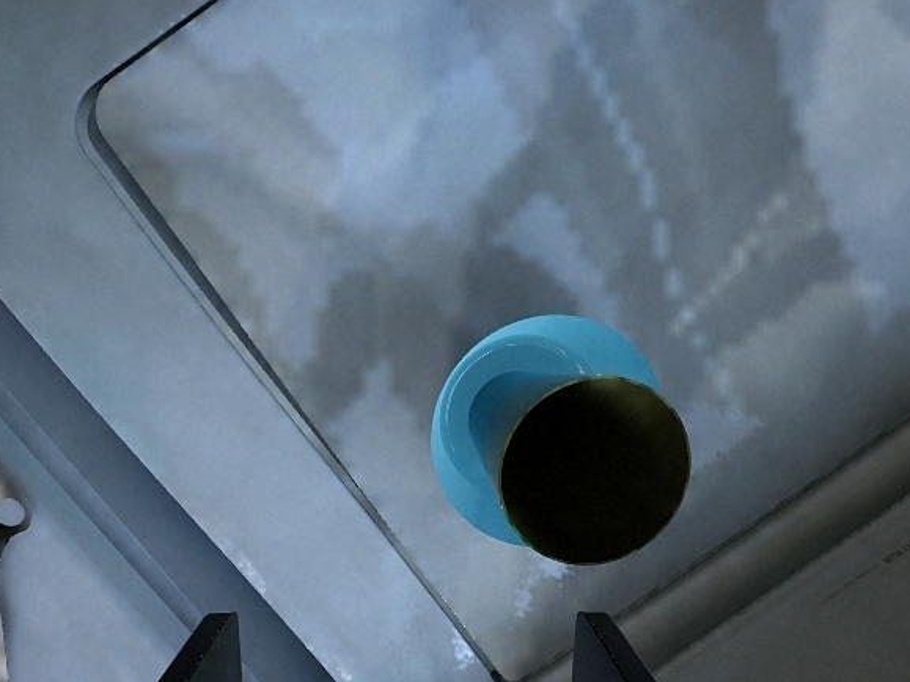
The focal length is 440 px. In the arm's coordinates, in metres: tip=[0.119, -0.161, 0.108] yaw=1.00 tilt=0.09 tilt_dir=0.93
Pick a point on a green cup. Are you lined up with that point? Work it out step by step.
Green cup: pixel (594, 480)
Going straight down, the gripper lands at: (382, 452)
Offset right in the image ≈ 0.103 m
Offset up in the image ≈ 0.000 m
Image right, in the arm's axes = (cos(yaw), sin(yaw)) = (cos(1.00), sin(1.00)) = (0.540, 0.841)
Image up, in the arm's axes = (-sin(yaw), cos(yaw)) = (-0.841, 0.540)
Move = offset right * image right + offset up * image up = 0.103 * (0.540, 0.841) + 0.000 * (-0.841, 0.540) = (0.056, 0.087) m
Target = tip + move = (0.119, -0.161) + (0.056, 0.087) = (0.175, -0.074) m
Length of the move = sqrt(0.056^2 + 0.087^2) = 0.103 m
Lined up (within 0.02 m)? 0.103 >= 0.02, so no
